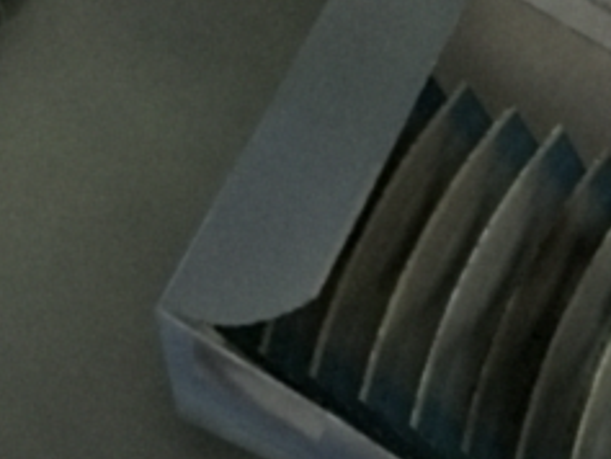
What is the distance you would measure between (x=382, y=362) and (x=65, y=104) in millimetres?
112

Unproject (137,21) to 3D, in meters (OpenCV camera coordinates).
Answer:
(-0.034, -0.043, 0.282)

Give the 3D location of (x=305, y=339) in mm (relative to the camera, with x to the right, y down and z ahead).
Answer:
(0, 17, 201)

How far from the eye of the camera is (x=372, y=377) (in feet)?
0.626

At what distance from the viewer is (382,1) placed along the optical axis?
18.9 cm

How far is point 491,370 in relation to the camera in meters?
0.192

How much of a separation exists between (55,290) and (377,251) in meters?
0.087

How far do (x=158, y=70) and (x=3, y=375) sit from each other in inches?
2.71

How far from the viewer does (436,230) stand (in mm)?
201

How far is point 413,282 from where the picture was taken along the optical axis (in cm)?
19.8

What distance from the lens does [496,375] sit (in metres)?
0.194

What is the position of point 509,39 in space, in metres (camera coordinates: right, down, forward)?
(0.031, -0.029, 0.203)

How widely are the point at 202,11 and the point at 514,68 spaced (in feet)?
0.307

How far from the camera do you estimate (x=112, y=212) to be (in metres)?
0.270

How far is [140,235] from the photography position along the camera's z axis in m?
0.268

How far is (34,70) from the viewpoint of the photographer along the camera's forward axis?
0.916 ft
